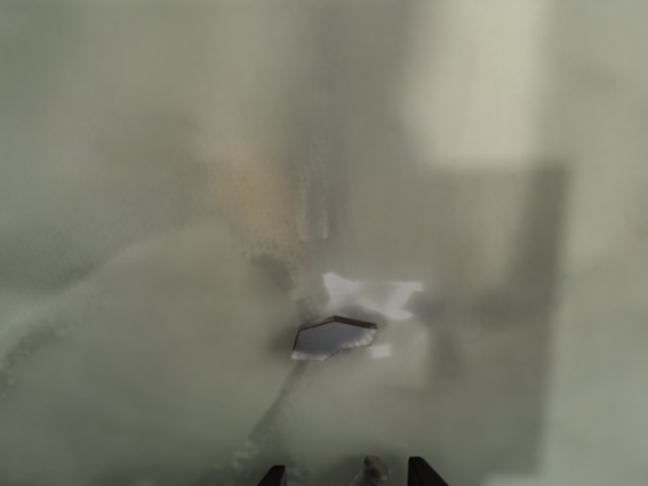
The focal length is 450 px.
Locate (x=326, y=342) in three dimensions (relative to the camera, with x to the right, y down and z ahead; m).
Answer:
(0.000, 0.021, 0.092)

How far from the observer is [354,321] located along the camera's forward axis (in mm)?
93

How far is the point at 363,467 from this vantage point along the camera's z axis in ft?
0.319

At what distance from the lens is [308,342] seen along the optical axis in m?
0.092

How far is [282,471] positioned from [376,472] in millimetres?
21

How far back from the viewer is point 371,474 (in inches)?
3.76

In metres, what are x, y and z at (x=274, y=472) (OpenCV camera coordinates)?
(-0.011, 0.050, 0.097)

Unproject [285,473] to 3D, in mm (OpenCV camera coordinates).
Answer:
(-9, 52, 101)

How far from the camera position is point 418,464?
0.308ft

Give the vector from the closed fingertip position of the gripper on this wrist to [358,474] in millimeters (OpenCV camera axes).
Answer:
(2, -4, -3)

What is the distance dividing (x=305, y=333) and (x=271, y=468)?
3.3 centimetres

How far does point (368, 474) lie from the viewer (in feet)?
0.314

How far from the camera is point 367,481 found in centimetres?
9.7

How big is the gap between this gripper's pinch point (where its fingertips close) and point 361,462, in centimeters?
0.9

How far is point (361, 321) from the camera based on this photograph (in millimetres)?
93

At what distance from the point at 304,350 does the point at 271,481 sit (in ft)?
0.091

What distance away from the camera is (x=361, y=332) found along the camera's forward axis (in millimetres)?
92
